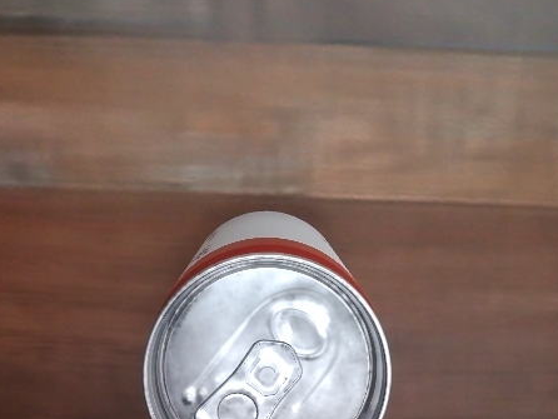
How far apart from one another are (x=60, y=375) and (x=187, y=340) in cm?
11.1

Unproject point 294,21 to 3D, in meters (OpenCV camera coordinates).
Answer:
(0.005, -0.065, 0.201)

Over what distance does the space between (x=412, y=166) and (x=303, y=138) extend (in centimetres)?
4.0

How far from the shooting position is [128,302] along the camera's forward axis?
0.684 ft

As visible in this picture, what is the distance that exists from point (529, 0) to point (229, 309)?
15.8 centimetres

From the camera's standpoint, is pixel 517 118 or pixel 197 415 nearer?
pixel 197 415

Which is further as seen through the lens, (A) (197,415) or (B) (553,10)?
(B) (553,10)

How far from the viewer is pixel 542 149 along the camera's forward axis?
8.15 inches

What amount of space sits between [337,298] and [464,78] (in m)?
0.116

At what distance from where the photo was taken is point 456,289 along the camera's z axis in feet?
0.692

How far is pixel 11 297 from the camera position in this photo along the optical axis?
0.680 ft

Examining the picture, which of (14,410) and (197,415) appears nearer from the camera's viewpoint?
(197,415)

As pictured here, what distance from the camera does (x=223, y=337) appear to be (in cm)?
12.3

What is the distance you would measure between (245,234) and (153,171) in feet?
0.235

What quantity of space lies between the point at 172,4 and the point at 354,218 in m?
0.099

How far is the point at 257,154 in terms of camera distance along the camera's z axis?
0.671 feet

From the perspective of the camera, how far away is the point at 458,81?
204mm

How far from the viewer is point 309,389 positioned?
4.89 inches

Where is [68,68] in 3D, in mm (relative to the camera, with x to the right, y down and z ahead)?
(-73, -49, 200)

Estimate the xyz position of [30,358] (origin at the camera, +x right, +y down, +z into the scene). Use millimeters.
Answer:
(-90, 54, 209)

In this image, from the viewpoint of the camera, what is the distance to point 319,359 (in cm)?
12.4
